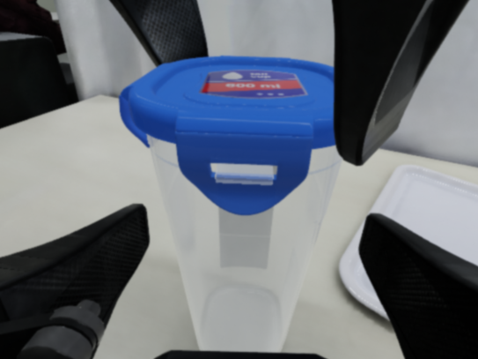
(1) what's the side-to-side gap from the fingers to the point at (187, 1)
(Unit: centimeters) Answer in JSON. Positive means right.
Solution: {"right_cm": -3.0}
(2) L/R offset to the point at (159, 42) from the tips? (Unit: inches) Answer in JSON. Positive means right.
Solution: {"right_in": -1.6}
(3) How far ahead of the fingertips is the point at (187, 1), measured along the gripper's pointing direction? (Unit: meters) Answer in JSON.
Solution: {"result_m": 0.031}
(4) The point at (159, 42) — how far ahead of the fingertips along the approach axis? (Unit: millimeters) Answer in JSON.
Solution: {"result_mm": 22}
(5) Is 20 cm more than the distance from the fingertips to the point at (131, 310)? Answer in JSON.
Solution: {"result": true}
